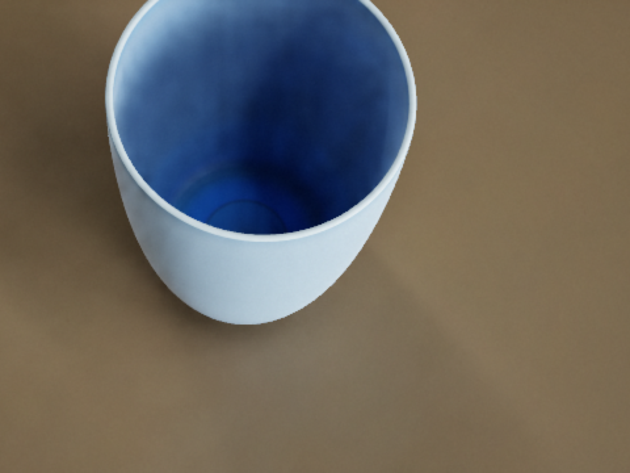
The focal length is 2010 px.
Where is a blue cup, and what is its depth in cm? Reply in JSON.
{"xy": [256, 197], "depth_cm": 60.2}
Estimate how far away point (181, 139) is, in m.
0.58
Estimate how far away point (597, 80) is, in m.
0.62
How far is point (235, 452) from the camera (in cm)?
57.6
